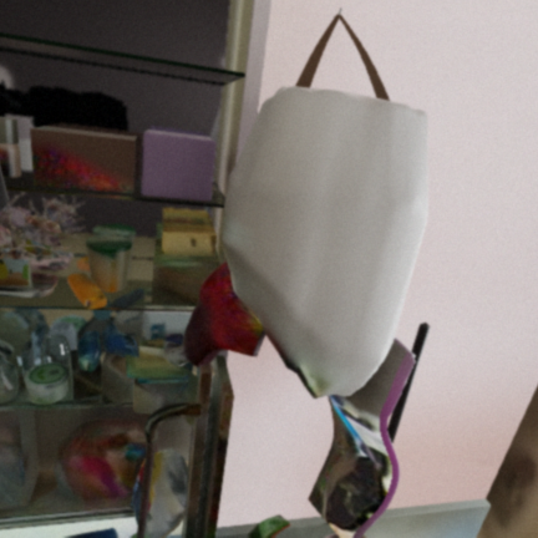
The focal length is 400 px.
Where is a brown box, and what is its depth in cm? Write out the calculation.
Location: (51, 155)
Endpoints: (80, 189), (84, 130)
Apparent span = √((84 − 80)² + (189 − 130)²) = 59 px
Actual span ≈ 11.9 cm
Distance = focal length × actual span ÷ apparent span = 400 × 11.9 ÷ 59 = 80.7 cm
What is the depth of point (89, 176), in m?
0.822
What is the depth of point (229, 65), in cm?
91.9
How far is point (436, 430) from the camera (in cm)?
128.8
